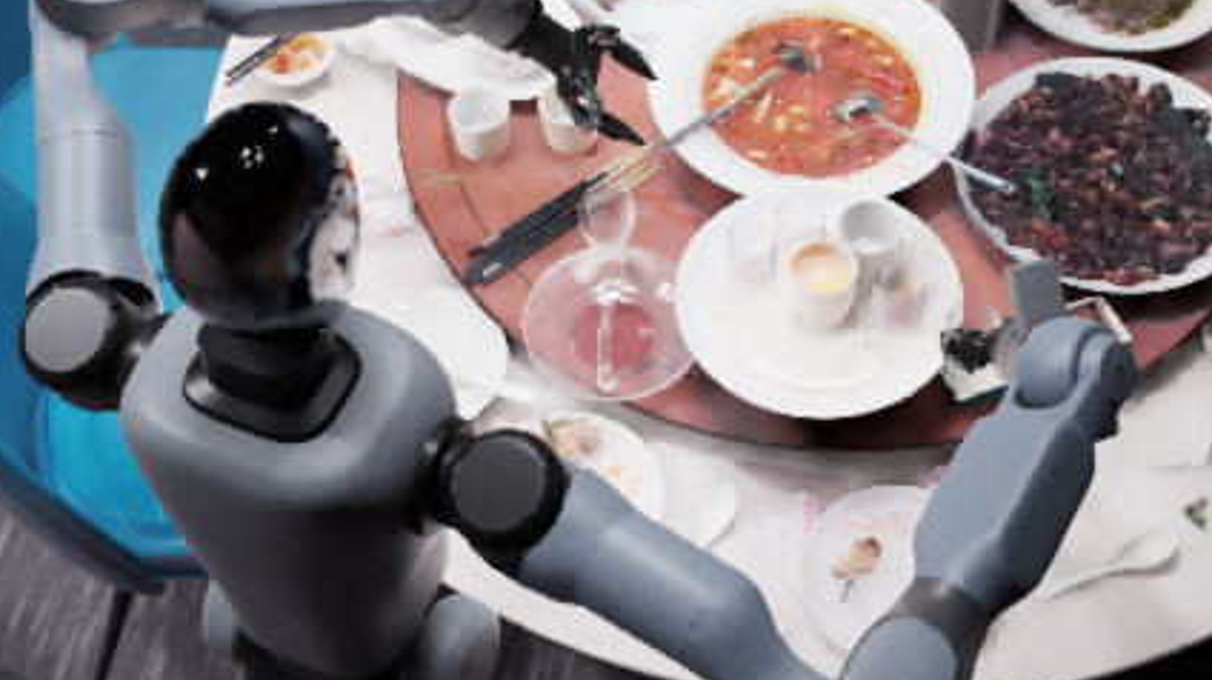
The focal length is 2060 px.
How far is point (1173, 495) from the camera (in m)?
2.198
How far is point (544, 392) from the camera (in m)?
2.317
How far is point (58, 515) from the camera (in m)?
2.465
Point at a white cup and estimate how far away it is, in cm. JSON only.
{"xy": [490, 141], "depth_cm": 245.4}
